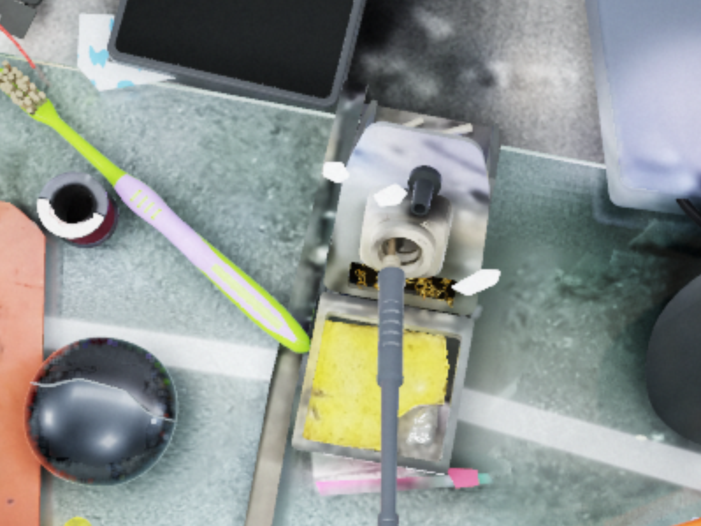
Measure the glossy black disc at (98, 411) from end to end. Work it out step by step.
Actual size: about 6.6 cm
Opposite edges: (22, 411), (177, 411)
Size in the image = 177 - 22 = 155 px
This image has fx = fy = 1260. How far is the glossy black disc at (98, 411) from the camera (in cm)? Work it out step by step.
Depth = focal length * actual size / size in the image = 1260 * 6.6 / 155 = 53.7 cm
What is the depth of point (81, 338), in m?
0.589
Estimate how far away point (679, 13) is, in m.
0.610
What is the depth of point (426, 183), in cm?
52.0
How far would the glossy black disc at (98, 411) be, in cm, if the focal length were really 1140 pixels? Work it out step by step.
Depth = focal length * actual size / size in the image = 1140 * 6.6 / 155 = 48.5 cm
